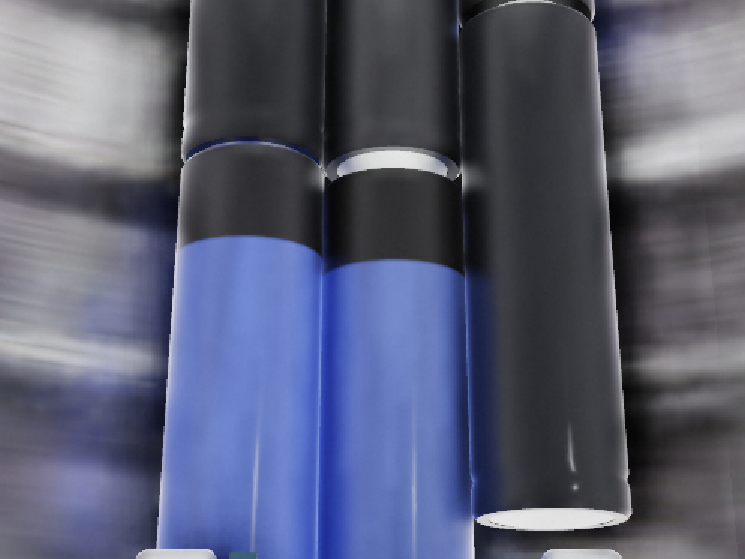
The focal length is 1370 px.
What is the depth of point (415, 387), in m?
0.122
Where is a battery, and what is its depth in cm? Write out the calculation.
Pixel: (371, 342)
Edge pixels: (319, 435), (469, 435)
Apparent span = 469 − 319 = 150 px
Actual span ≈ 1.4 cm
Distance = focal length × actual span / apparent span = 1370 × 1.4 / 150 = 12.8 cm
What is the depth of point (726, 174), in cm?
13.5
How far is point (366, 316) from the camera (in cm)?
12.5
